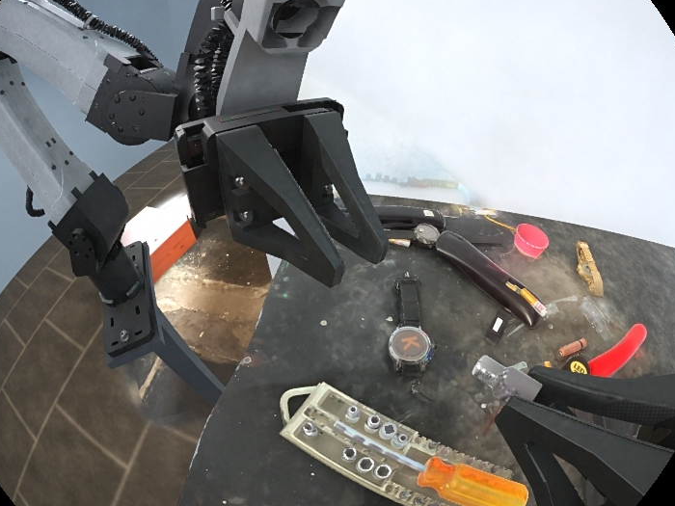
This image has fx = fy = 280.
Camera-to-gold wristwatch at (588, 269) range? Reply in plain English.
Estimated at 324 mm.
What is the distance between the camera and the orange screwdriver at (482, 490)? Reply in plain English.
Somewhere near 126 mm.
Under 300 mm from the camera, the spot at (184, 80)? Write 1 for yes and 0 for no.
1
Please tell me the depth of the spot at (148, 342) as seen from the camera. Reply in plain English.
I'd estimate 249 mm.
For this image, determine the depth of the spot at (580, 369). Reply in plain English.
Depth: 192 mm.
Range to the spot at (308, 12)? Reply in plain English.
It's 87 mm away.
